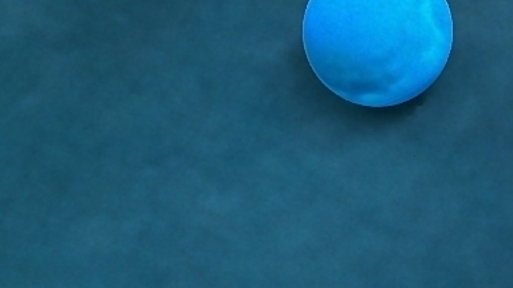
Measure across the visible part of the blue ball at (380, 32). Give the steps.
True size ≈ 6.2 cm
Opposite edges: (302, 32), (452, 32)
Size in the image = 452 − 302 = 150 px
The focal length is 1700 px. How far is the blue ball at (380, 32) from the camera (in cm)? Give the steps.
Depth = focal length × true size / size in the image = 1700 × 6.2 / 150 = 70.3 cm
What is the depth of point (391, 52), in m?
0.688
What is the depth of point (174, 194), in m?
0.711
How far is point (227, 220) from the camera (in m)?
0.701
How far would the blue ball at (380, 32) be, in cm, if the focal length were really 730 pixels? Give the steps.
Depth = focal length × true size / size in the image = 730 × 6.2 / 150 = 30.2 cm
